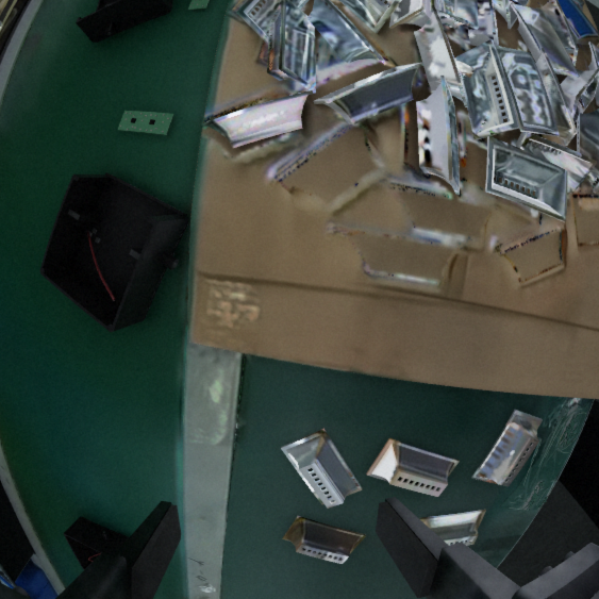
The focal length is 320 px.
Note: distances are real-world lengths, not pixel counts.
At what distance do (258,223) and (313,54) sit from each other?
120 mm

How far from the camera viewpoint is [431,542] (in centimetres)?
6.7

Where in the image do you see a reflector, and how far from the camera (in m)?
(290,32), 0.158 m

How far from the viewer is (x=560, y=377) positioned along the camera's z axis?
6.88 inches

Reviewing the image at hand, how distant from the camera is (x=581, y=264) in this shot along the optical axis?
0.536ft

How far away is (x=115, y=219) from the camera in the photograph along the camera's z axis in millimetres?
193

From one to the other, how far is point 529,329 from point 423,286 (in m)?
0.086

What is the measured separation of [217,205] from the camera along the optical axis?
0.182 meters

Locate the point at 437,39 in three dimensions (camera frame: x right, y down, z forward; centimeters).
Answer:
(8.9, -15.6, 13.4)

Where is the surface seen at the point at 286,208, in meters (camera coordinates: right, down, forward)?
(-0.007, -0.053, 0.179)

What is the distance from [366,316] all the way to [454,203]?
0.288 ft

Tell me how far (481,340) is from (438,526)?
0.160m

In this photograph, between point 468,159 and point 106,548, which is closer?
point 468,159

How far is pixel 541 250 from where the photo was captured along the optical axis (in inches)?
6.55

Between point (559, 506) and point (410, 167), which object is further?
point (559, 506)

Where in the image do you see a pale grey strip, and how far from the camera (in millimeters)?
(210,512), 222 millimeters

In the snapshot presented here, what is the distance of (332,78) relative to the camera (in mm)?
165

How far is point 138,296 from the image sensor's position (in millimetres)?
179

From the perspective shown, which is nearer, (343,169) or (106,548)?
(343,169)
